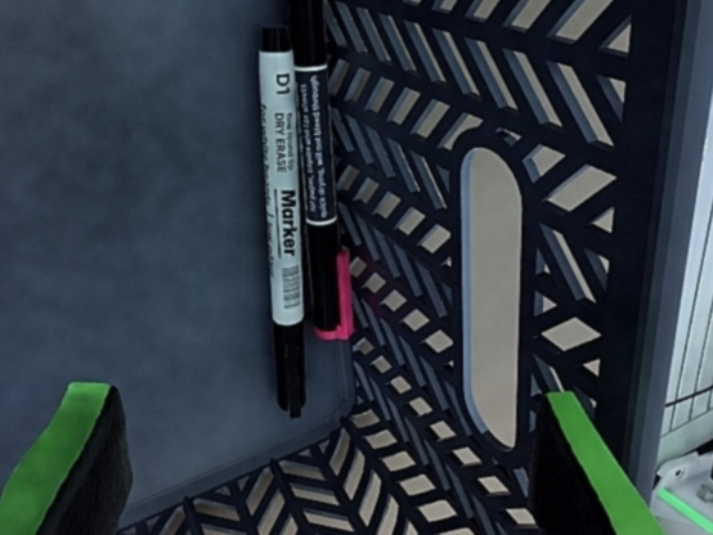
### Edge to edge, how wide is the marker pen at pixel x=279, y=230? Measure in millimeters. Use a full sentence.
The width across the marker pen at pixel x=279, y=230 works out to 10mm.

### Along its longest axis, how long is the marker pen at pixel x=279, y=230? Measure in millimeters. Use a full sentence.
Measured end to end, the marker pen at pixel x=279, y=230 is approximately 99mm.

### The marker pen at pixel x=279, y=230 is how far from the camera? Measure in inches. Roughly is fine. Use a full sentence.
Looking through the camera, the marker pen at pixel x=279, y=230 is about 8in away.

